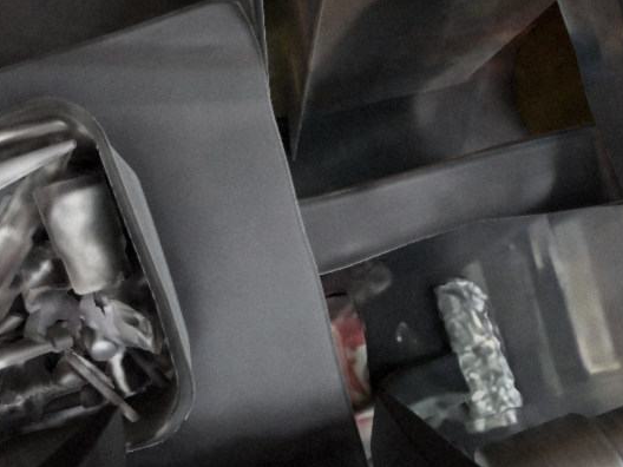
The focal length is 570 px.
Is the short metal cylinder at [92, 231] nearer to the camera than the foil wrapper at [464, 316], or the other way round?
the short metal cylinder
Tell me the distance from the camera to the point at [486, 139]. Give it in centimetres.
73.9 centimetres
Is the point at [447, 427] more than 100 centimetres from where the picture was taken? Yes or no?
no
